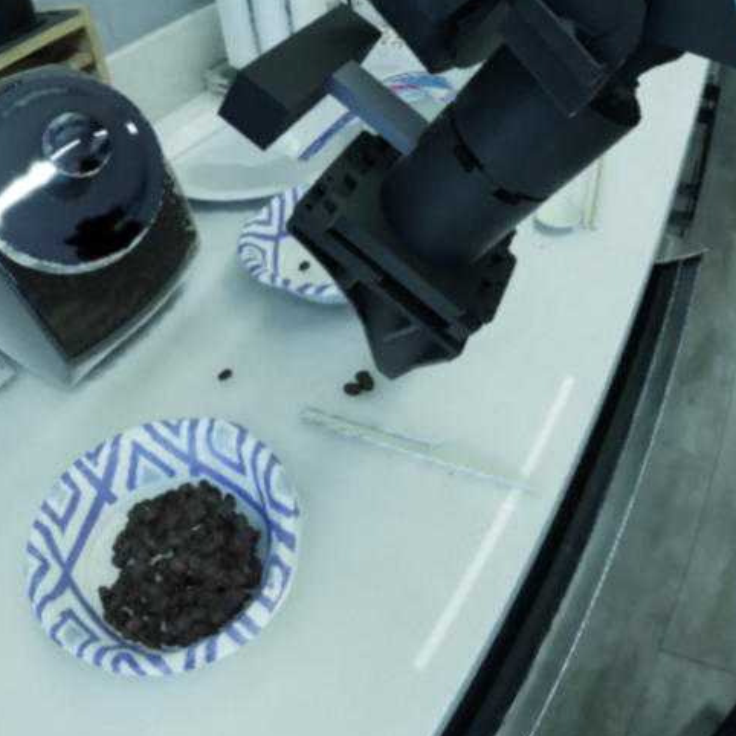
Tell me the distance between the camera and the black holder at (0,6). Give it in m.
Around 0.418 metres
how far away is the pale plastic knife at (396,445) from the camera in this shot
Give it in m.
Around 0.372 metres
the spot at (208,31) further from lens than the spot at (632,362)
Yes
the depth at the spot at (573,8)? Give it in m.
Around 0.148 metres
For this image, is the bowl at (57,576) less than 0.5 metres away from the camera?
Yes
So how far away from us is the spot at (565,71) in this picture? Give it in m.
Around 0.163 metres
